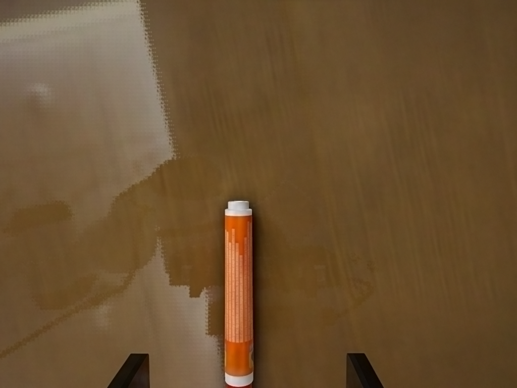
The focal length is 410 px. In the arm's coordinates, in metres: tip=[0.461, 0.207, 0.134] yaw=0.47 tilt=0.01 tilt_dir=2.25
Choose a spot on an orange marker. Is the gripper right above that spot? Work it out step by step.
Orange marker: at (236, 246)
Going straight down, the gripper lands at: (250, 325)
Offset right in the picture ≈ -0.008 m
Offset up in the picture ≈ 0.046 m
Picture right, in the arm's axes = (cos(yaw), sin(yaw)) = (cos(0.47), sin(0.47)) = (0.892, 0.453)
Picture up, in the arm's axes = (-sin(yaw), cos(yaw)) = (-0.453, 0.892)
Move = offset right × picture right + offset up × picture up = -0.008 × (0.892, 0.453) + 0.046 × (-0.453, 0.892) = (-0.028, 0.037) m
Goal = tip + move = (0.461, 0.207) + (-0.028, 0.037) = (0.433, 0.244) m
Length of the move = √((-0.028)² + 0.037²) = 0.046 m
Lined up (within 0.02 m)? 0.046 ≥ 0.02, so no
